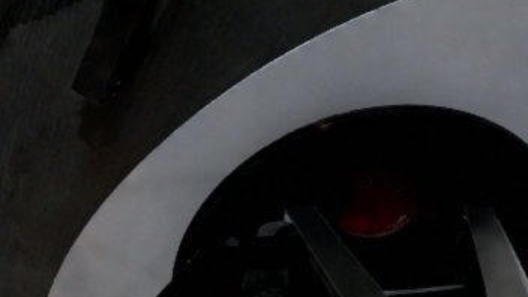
The physical width of the red fruit at pixel (371, 200) comes out to 1.5 inches.
